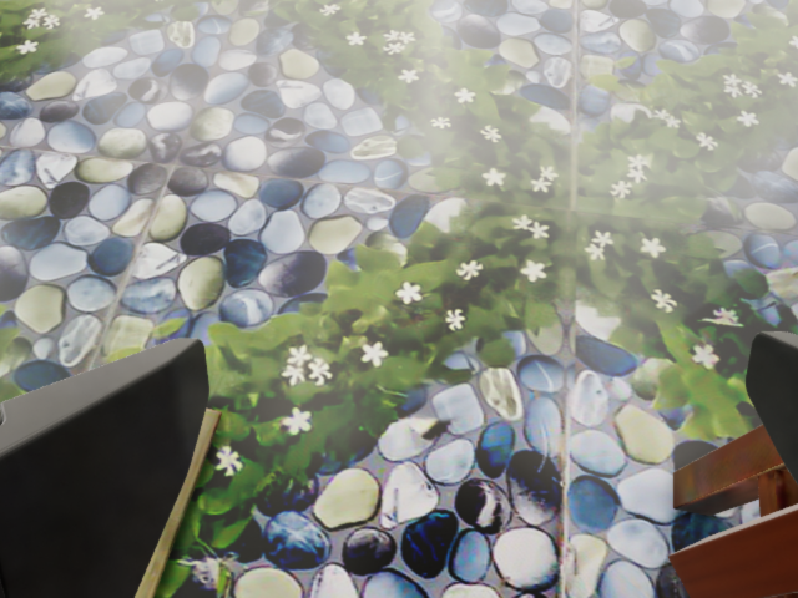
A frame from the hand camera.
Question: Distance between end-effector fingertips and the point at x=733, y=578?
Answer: 29.1 cm

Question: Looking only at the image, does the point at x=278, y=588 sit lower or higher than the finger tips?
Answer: lower

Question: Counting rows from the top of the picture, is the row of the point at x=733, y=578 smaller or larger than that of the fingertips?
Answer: larger

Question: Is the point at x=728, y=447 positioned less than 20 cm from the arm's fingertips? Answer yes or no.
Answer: no

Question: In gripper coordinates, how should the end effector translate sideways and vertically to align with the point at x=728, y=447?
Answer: 20.0 cm right, 19.7 cm down

